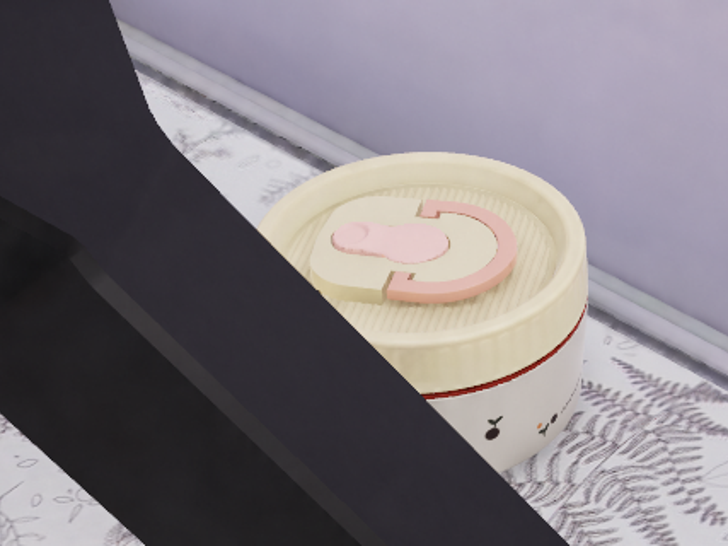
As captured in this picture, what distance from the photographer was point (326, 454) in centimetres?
30.5

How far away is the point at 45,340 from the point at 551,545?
3.93 inches

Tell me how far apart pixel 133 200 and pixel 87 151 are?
0.011 meters

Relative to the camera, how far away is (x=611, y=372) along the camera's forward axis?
0.721 metres

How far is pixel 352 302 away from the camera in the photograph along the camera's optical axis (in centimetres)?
67.1

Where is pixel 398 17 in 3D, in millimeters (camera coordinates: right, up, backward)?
(15, 114, -886)

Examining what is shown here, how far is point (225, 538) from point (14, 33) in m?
0.085

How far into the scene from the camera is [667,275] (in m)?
0.826

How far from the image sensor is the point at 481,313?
66.1cm

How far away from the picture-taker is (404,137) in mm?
923

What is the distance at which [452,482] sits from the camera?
328 millimetres

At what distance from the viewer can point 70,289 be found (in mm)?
287

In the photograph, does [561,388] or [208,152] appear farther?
[208,152]

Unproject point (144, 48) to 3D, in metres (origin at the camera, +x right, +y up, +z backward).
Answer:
(-0.108, 0.110, -0.969)

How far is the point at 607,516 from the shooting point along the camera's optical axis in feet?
2.164

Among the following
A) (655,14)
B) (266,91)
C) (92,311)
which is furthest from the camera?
(266,91)

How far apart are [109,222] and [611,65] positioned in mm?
526

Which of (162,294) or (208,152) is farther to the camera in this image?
(208,152)

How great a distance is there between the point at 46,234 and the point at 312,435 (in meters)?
0.054

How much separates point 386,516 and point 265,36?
68.4 cm

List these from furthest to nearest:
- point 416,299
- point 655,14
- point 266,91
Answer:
point 266,91
point 655,14
point 416,299

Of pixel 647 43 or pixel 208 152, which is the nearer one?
pixel 647 43

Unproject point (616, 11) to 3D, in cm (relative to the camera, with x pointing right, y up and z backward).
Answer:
(9.9, 10.3, -77.8)
